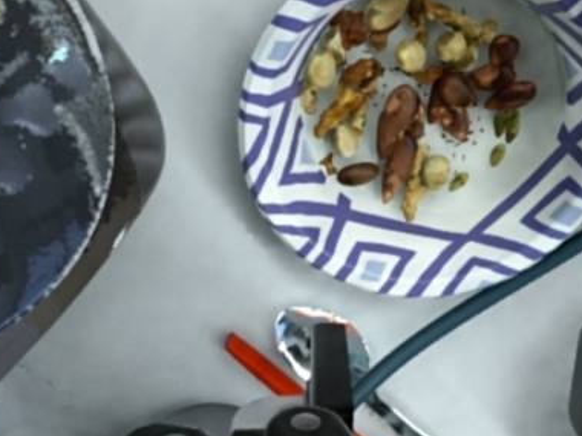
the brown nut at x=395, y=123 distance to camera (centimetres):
33.9
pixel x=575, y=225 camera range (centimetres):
33.3
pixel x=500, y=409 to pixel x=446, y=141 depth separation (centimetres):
7.3
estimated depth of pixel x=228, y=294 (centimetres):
40.0
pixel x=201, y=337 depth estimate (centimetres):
41.3
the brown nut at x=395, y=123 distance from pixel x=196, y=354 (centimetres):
16.2
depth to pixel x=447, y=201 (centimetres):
37.0
